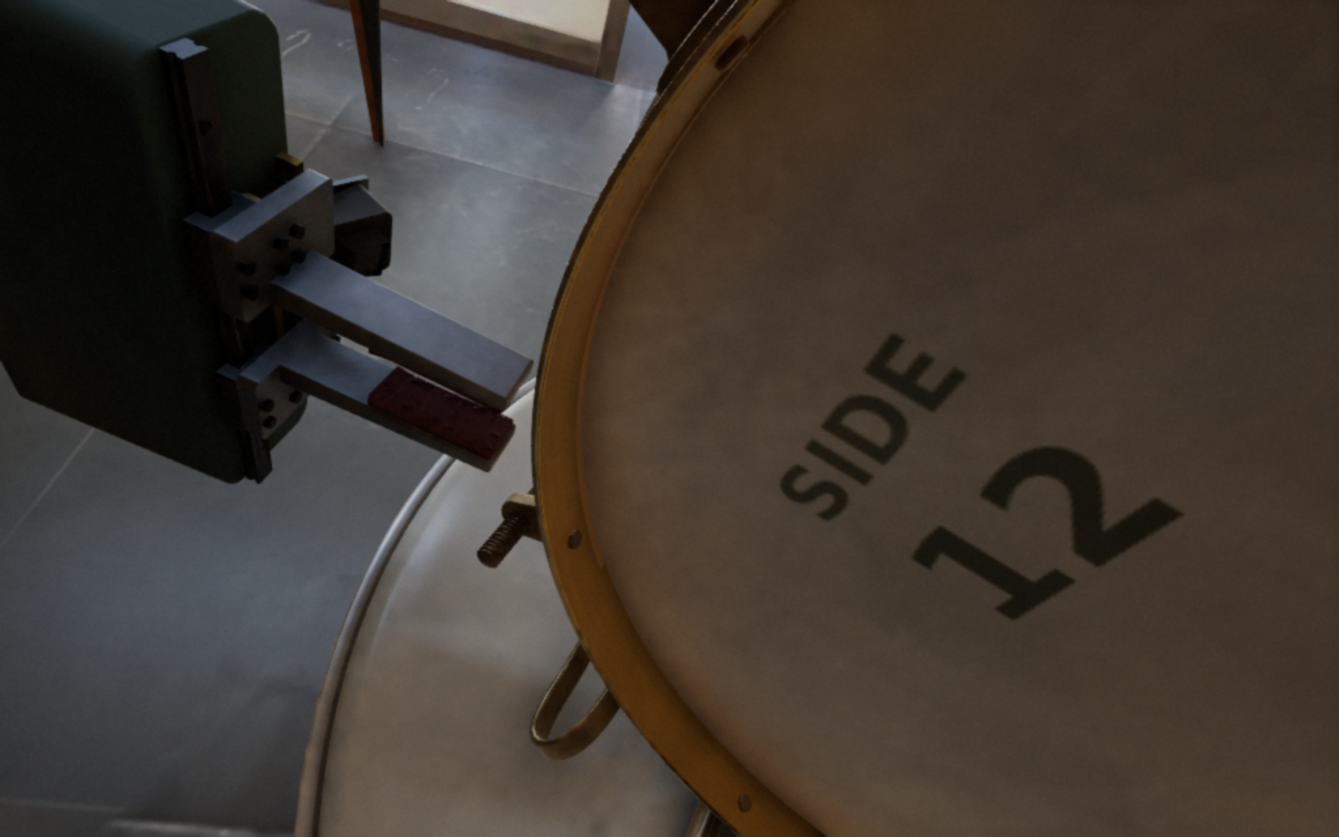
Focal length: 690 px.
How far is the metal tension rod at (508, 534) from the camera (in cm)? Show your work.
Physical size ≈ 1.6 cm
Endpoints: (482, 564), (525, 515)
Size in the image = sqrt((525 - 482)^2 + (564 - 515)^2) = 65 px
Depth = focal length * physical size / size in the image = 690 * 1.6 / 65 = 17.0 cm
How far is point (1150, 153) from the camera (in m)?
0.08
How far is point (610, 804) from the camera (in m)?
0.23
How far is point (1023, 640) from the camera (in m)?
0.14
